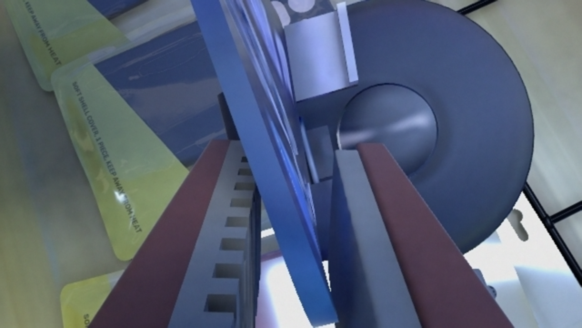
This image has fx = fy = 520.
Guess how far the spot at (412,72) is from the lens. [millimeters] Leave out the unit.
169

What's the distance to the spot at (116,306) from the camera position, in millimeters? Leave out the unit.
35

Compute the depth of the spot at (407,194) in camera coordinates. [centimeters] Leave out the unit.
5.4

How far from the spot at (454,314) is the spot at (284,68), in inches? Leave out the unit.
3.0

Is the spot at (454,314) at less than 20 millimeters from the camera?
no

